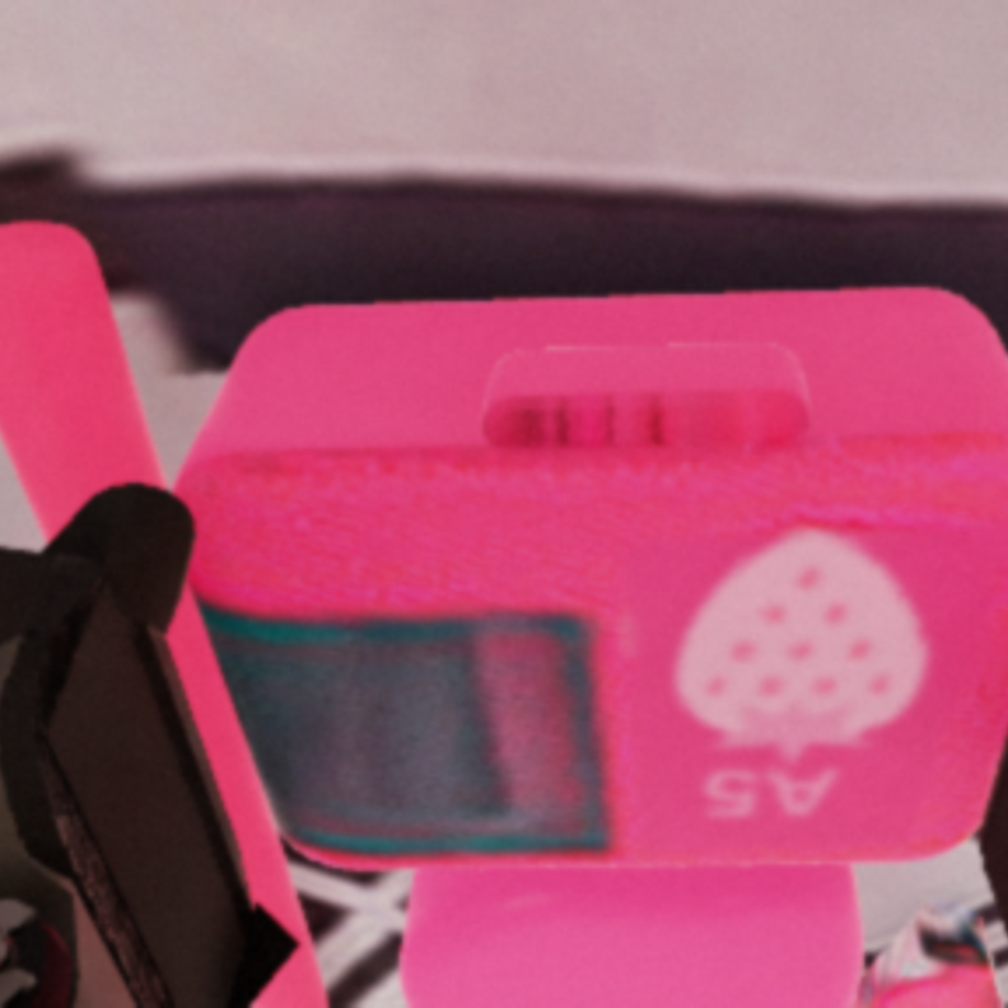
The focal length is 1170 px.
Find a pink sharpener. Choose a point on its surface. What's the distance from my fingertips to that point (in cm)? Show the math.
Where the fingertips would meet: pixel (620, 609), depth ~ 13.2 cm
Pink sharpener: pixel (568, 544), depth ~ 10.9 cm
Ahead = object depth - fingertip depth = 10.9 - 13.2 = -2.3 cm
Right of the fingertips ~ -0.5 cm
Down from the fingertips ~ -0.8 cm
Total distance = sqrt(ahead**2 + right**2 + down**2) = sqrt((-2.3)**2 + (-0.5)**2 + (-0.8)**2) = 2.5 cm
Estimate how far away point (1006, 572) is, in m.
0.110
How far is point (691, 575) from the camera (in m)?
0.111
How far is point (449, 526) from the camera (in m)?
0.108
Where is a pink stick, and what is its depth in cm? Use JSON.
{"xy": [78, 432], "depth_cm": 13.4}
